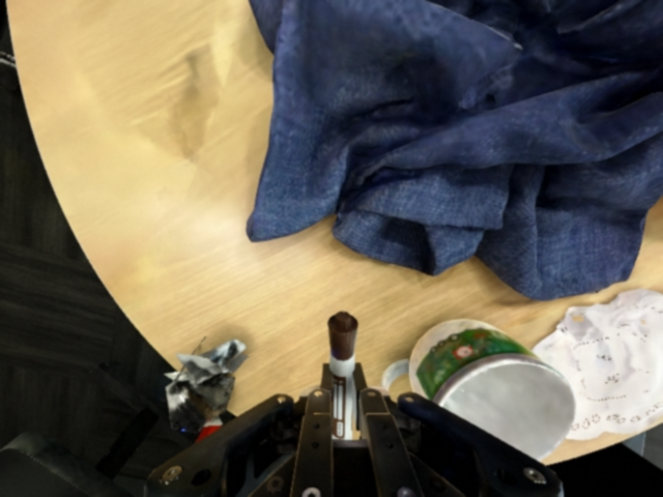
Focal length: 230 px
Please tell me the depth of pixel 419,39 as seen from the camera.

13.2 cm

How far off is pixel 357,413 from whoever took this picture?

12.6 cm

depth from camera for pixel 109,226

22.9 cm

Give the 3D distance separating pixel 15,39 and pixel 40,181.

111.3 cm

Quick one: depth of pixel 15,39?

19.1 cm

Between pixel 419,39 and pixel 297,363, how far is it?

30.8 cm

